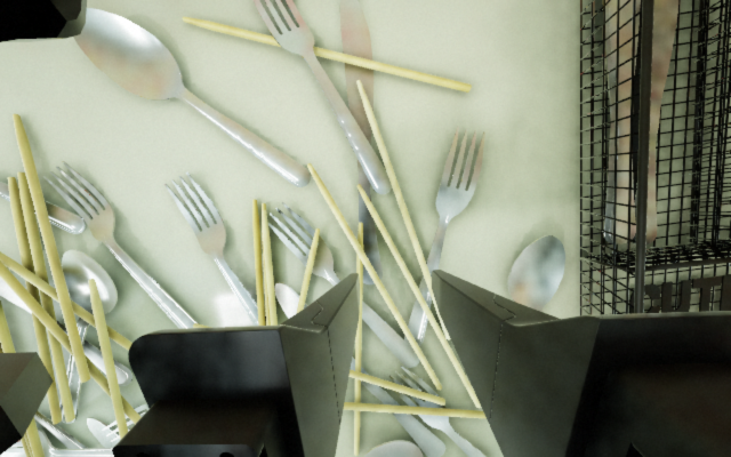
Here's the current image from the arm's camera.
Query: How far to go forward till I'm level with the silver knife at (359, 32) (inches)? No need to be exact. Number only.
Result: 3
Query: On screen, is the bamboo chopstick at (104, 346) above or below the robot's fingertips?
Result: Below
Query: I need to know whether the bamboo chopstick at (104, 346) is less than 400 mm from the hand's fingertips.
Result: Yes
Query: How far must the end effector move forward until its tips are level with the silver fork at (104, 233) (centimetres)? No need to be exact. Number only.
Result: 5
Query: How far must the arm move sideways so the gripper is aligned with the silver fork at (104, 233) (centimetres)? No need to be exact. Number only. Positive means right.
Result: -22
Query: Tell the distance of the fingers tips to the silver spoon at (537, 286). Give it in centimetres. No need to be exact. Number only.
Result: 14
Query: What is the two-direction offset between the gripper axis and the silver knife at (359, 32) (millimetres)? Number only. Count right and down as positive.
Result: [-22, -149]
